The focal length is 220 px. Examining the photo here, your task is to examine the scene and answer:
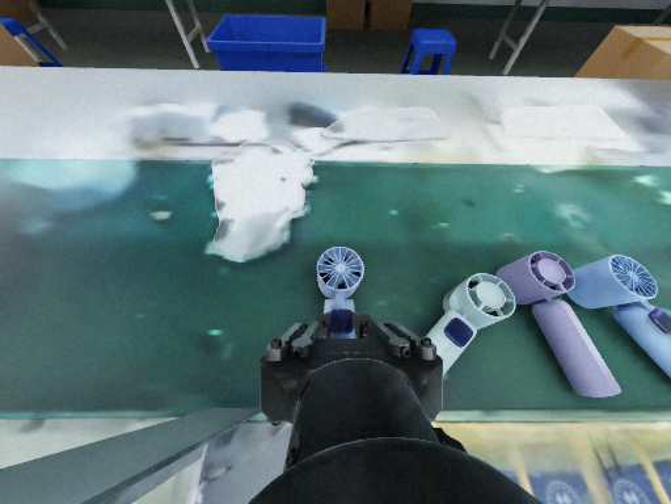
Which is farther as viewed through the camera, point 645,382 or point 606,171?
point 606,171

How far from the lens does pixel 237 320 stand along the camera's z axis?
0.895 ft

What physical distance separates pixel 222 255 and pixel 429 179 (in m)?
0.382

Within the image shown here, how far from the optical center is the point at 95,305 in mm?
279

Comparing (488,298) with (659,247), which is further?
(659,247)

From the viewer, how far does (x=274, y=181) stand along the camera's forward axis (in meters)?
0.350

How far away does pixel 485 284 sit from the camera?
0.809ft

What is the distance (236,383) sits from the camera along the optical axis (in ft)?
0.783

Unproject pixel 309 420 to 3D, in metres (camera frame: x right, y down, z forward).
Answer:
(-0.007, 0.048, 0.063)

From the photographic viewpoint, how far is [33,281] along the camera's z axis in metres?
0.293

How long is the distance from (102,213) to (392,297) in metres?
0.475

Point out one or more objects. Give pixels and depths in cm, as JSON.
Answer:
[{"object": "white sheet", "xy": [558, 129], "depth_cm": 48.3}, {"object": "large white cloth", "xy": [243, 188], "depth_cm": 34.6}, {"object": "handheld fan", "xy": [616, 271], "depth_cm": 25.8}]

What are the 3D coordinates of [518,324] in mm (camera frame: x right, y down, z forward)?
(232, 92, 277)

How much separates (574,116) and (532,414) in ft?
2.144

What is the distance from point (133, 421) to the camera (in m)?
0.217

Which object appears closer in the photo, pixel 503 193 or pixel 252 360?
pixel 252 360

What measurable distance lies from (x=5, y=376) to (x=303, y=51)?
4.601 feet

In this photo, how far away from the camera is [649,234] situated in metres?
0.355
